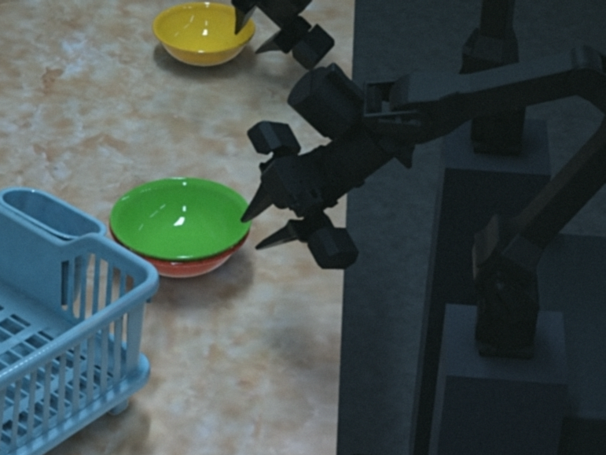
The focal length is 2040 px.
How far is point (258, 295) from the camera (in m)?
2.464
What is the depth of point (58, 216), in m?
2.365
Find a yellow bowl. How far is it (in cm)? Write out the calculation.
Pixel: (203, 46)
Edge pixels: (154, 34), (254, 34)
Size in the image = 254 - 154 = 100 px
Real size ≈ 14.2 cm
Distance from the camera = focal length * real size / size in the image = 2040 * 14.2 / 100 = 289.7 cm
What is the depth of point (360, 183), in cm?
228.6
